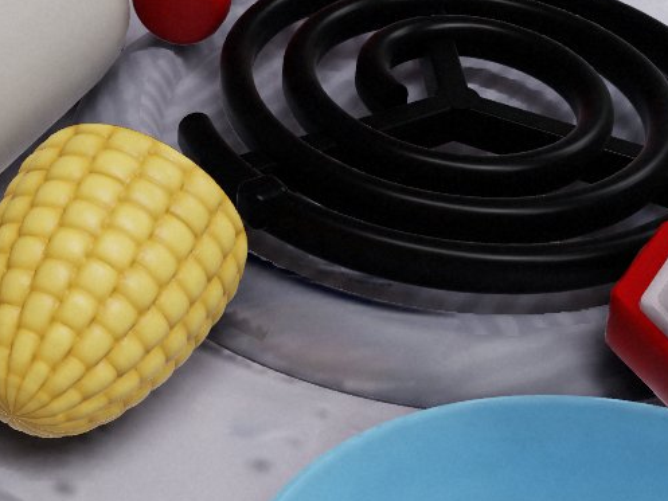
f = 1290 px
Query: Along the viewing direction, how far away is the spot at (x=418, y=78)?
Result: 25.9cm
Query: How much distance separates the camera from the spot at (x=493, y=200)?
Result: 20.4cm
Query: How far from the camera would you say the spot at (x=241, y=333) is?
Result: 19.3cm
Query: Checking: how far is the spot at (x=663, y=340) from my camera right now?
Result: 17.6cm
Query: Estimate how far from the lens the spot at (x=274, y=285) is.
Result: 19.5cm
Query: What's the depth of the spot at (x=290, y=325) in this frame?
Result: 19.2cm
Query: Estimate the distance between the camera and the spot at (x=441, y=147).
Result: 24.0cm
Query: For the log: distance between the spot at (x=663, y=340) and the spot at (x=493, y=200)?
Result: 3.9cm
